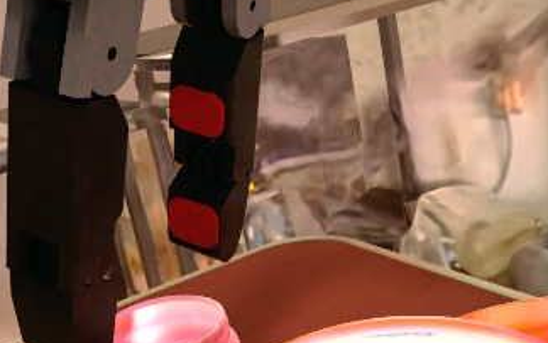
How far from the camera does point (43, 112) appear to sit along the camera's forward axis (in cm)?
30.1

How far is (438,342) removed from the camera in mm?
300

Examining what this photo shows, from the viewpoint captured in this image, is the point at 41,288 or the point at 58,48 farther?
the point at 41,288

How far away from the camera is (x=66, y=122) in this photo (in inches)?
11.70

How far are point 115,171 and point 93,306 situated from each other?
67mm

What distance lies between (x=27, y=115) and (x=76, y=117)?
2.6 centimetres

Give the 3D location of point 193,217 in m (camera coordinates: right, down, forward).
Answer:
(-0.048, 0.027, 0.452)

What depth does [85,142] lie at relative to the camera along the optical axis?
0.992ft

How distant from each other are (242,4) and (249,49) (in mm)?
30

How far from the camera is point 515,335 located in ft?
0.947

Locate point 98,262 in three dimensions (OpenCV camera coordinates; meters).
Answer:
(-0.079, 0.041, 0.337)

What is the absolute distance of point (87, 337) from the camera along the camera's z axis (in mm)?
348

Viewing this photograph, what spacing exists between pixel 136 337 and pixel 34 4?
23.8cm

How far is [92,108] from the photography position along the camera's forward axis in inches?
11.82

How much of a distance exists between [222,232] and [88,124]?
0.167 m

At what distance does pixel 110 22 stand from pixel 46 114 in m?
0.045

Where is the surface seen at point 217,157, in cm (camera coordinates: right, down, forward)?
(-3.3, -0.8, 44.6)

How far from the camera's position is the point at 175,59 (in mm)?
421

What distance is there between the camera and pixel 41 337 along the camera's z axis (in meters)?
0.354

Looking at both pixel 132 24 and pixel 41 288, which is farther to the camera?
pixel 41 288

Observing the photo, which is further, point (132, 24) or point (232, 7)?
point (232, 7)

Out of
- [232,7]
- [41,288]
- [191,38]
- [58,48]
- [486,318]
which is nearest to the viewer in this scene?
[58,48]

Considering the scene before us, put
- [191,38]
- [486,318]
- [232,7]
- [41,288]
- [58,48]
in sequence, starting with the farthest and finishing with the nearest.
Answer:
[486,318] > [191,38] > [232,7] > [41,288] > [58,48]
